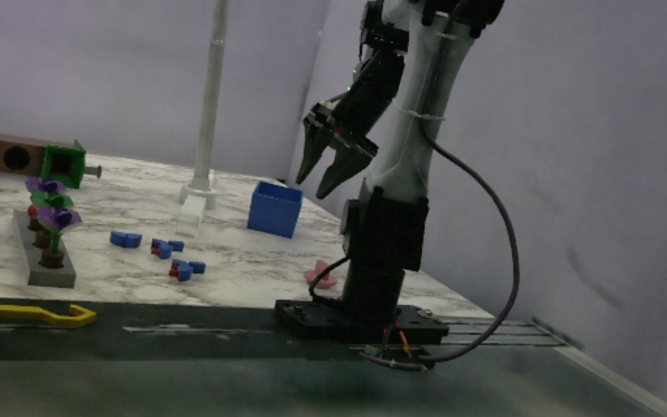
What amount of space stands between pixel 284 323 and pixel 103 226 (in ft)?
1.079

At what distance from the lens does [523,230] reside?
111.1 cm

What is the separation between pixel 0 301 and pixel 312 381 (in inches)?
11.50

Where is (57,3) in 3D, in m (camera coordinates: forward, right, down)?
(1.373, -0.482, -0.359)

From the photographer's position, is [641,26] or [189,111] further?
[189,111]

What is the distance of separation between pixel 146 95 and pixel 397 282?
831 millimetres

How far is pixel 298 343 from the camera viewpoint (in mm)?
790

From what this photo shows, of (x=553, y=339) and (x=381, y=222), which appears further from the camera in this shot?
(x=553, y=339)

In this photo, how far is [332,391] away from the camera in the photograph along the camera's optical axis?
70.0 centimetres

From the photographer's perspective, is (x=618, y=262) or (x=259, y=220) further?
(x=259, y=220)

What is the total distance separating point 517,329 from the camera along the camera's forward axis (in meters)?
1.032

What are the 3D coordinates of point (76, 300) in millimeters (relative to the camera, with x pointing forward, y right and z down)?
(761, -250, 89)

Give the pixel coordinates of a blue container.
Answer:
(267, 207)

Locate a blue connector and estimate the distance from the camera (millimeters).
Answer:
(186,270), 883 millimeters

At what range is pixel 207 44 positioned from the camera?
5.000 ft

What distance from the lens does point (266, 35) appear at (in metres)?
1.577

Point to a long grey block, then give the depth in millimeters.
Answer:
(55, 276), 774 millimeters

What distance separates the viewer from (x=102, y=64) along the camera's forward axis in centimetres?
143.9

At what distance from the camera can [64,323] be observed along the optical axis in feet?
2.279

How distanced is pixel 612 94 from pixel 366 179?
36.8 centimetres

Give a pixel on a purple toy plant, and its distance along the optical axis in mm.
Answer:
(51, 220), 758 mm

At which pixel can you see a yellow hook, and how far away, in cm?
(14, 312), 68.5 cm
